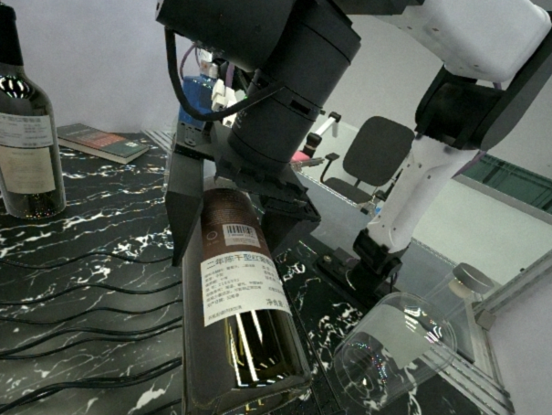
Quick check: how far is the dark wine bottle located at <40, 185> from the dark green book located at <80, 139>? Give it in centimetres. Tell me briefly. They're about 31 centimetres apart.
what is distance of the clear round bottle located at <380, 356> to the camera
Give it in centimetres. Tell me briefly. I'd estimate 27 centimetres.
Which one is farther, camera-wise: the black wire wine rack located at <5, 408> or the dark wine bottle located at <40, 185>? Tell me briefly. The dark wine bottle lies farther out.
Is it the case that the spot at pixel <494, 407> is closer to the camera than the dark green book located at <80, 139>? yes
